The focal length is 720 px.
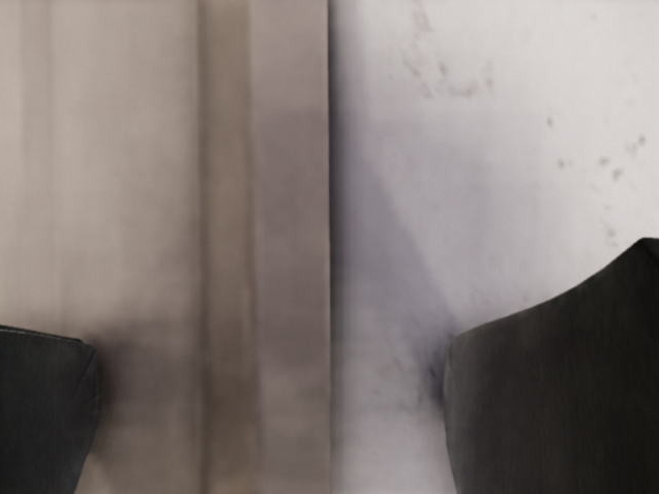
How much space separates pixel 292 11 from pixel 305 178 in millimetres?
22

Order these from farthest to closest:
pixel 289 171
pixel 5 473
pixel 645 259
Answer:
pixel 289 171
pixel 5 473
pixel 645 259

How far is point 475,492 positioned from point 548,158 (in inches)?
2.01

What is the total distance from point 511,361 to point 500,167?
0.163 ft

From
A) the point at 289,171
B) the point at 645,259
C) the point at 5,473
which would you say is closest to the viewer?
the point at 645,259

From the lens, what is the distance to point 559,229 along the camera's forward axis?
10.8 centimetres

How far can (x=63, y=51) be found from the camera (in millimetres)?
106

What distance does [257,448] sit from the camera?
9.5cm

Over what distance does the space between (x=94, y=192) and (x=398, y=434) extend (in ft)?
0.191

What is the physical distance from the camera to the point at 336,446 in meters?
0.108

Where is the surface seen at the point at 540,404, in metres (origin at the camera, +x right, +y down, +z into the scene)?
(0.016, 0.012, 0.055)

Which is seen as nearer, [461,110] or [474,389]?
[474,389]

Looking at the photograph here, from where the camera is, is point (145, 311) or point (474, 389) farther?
point (145, 311)

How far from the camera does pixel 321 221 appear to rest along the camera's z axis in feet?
0.313

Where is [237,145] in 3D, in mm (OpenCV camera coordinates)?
(-12, -14, 97)

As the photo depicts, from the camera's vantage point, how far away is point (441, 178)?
0.107 meters

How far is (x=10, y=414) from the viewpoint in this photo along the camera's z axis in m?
0.075

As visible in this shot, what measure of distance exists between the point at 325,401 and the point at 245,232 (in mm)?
25

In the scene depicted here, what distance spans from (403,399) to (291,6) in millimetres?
59

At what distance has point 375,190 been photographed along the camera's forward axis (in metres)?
0.107

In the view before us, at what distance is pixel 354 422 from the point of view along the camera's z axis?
108mm

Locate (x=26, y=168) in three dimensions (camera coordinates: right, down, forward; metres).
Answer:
(-0.044, -0.011, 0.105)

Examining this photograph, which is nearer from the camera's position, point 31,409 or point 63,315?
point 31,409
